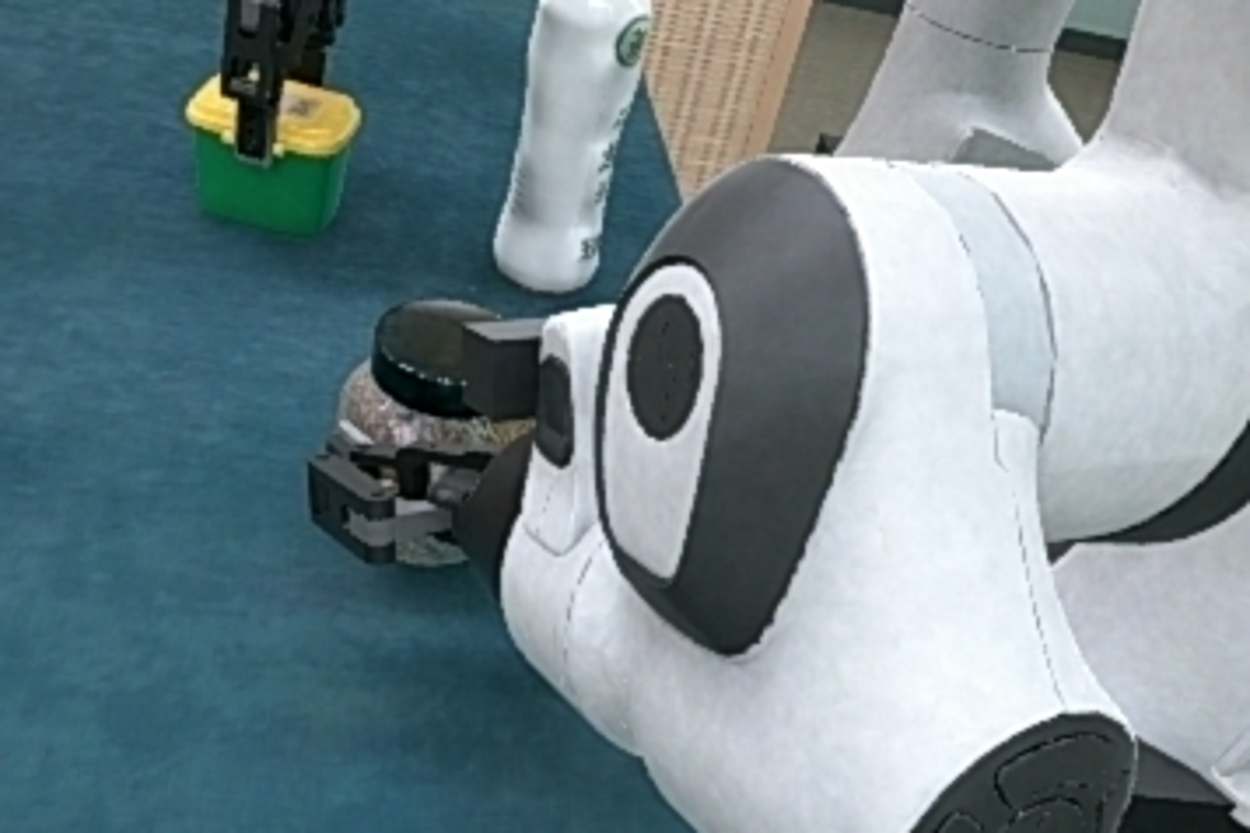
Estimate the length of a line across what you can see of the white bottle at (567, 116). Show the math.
True size: about 5.6 cm
Edges: (525, 108), (622, 128)
Apparent size = sqrt((622 - 525)^2 + (128 - 108)^2) = 99 px
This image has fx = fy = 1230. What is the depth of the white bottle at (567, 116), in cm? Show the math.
Depth = focal length * true size / apparent size = 1230 * 5.6 / 99 = 69.6 cm
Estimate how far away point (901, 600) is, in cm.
24.8
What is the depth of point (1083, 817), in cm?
26.1
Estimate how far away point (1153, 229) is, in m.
0.29
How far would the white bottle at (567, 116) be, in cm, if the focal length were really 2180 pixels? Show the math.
Depth = focal length * true size / apparent size = 2180 * 5.6 / 99 = 123.3 cm
